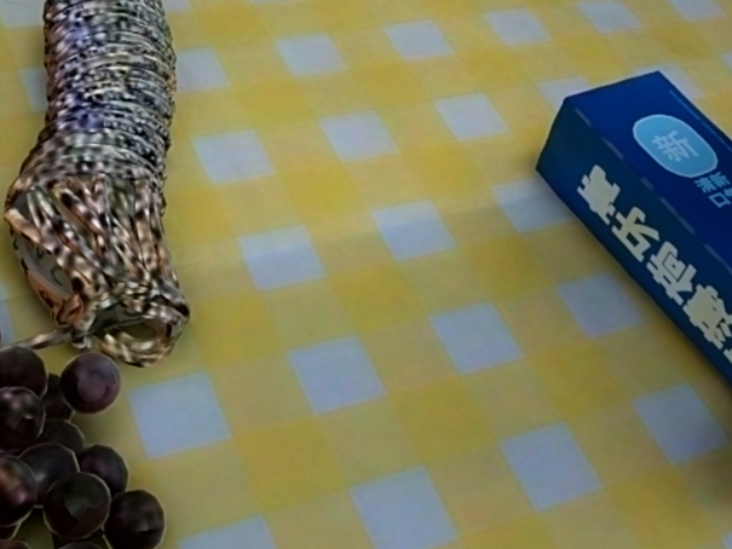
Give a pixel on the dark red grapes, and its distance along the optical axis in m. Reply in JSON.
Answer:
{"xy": [38, 428], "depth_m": 0.287}

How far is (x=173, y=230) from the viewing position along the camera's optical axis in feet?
1.26

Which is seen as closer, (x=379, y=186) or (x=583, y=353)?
(x=583, y=353)

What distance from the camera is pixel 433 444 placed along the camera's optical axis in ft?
1.14

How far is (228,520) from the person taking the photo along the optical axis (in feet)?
1.03

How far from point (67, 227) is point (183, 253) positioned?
54 millimetres

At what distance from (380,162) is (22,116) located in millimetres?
145

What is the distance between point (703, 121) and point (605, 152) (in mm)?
48

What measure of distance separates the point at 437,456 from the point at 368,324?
5.6 cm

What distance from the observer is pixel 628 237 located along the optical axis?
15.91 inches

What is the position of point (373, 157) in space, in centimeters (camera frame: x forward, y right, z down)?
(42.9, 0.3, -4.9)

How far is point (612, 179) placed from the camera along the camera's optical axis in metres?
0.40

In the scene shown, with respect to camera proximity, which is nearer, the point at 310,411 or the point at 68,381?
the point at 68,381

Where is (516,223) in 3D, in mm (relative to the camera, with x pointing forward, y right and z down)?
(420, 61, -21)

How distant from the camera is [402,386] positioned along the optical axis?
35.8cm

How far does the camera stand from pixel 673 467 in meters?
0.36

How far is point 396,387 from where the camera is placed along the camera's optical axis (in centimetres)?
35.8

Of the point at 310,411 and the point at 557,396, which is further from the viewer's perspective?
the point at 557,396
